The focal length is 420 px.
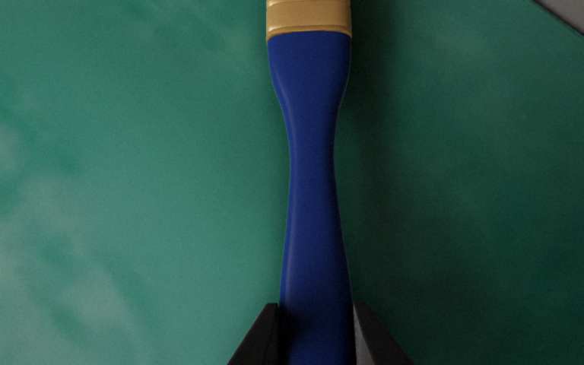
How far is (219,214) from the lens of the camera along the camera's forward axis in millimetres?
132

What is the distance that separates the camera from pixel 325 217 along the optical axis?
0.108m

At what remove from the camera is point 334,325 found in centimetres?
10.1

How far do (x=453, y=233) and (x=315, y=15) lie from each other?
7.8cm

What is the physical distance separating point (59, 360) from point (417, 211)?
116mm

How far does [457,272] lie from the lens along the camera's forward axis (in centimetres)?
12.4

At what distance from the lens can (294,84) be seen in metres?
0.120

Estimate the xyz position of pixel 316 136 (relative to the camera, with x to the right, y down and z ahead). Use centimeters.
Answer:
(0.7, -1.3, 11.5)

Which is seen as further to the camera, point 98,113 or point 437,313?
point 98,113

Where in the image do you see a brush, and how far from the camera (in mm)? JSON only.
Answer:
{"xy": [299, 60], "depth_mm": 121}

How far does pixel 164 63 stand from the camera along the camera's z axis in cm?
14.8

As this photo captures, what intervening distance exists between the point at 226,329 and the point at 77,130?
0.275ft

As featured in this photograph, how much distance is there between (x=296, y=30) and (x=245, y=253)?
0.069m

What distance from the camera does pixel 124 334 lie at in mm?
123

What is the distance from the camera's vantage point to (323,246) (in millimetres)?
106

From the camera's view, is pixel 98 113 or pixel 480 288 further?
pixel 98 113

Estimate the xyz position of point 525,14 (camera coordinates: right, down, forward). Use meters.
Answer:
(0.082, -0.059, 0.147)
